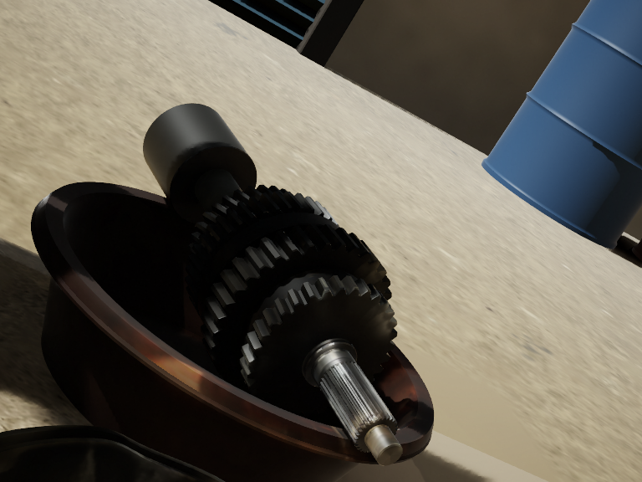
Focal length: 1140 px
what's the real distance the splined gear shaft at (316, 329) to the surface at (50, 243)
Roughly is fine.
approx. 24 centimetres
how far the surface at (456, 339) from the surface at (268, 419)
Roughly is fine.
approx. 102 centimetres
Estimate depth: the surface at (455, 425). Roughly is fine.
approx. 151 centimetres
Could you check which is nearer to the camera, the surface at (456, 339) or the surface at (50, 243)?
the surface at (50, 243)
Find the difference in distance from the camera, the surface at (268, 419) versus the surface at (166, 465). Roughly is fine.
approx. 21 centimetres
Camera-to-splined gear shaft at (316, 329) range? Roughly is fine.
approx. 98 centimetres
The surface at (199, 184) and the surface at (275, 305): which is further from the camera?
the surface at (199, 184)
